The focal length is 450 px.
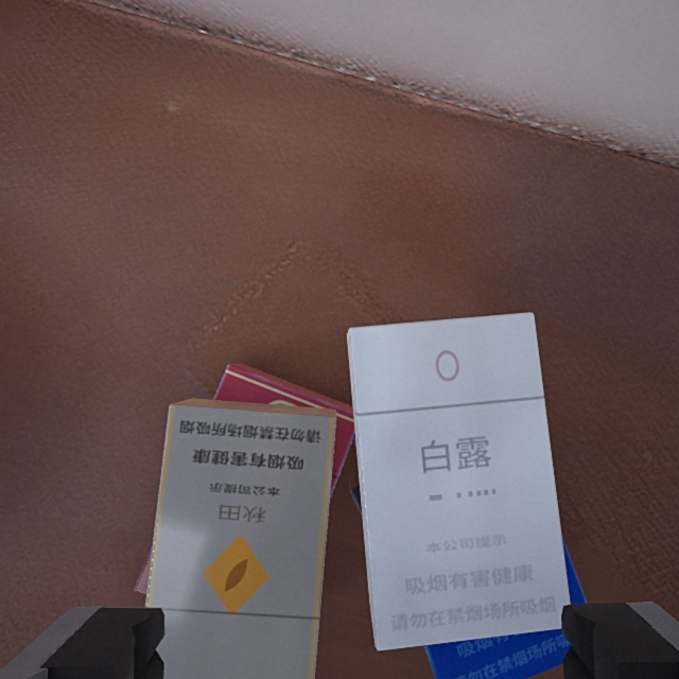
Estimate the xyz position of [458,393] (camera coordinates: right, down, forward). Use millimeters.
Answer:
(34, 16, 130)

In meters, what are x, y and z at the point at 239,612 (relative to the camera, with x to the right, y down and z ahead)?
(-0.031, 0.087, 0.149)

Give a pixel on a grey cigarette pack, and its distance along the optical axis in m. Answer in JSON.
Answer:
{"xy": [223, 484], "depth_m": 0.151}

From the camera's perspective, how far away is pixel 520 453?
0.129 meters

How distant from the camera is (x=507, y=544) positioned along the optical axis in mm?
127

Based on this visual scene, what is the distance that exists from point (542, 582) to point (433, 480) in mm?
41

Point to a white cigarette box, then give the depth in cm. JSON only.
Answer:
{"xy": [469, 424], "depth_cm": 12.9}

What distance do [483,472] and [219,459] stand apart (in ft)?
0.273

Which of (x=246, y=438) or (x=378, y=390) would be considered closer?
(x=378, y=390)

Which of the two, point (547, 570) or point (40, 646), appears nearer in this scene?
point (40, 646)

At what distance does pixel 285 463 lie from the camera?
5.94 inches

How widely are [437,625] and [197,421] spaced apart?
93mm

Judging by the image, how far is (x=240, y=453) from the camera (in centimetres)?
15.1

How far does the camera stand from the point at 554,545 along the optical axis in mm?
127

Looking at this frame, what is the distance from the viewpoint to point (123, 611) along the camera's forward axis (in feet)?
0.253

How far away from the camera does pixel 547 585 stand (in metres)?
0.127

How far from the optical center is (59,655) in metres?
0.067

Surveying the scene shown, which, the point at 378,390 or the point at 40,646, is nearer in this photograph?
the point at 40,646
